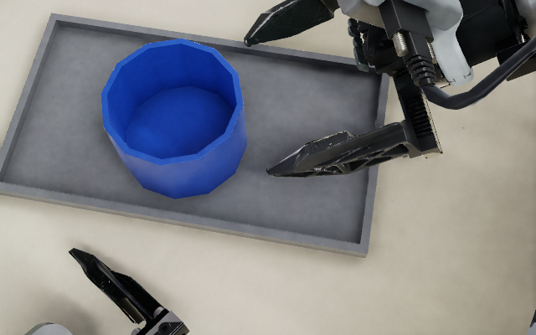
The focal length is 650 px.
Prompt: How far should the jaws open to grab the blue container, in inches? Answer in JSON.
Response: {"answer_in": 3.0}

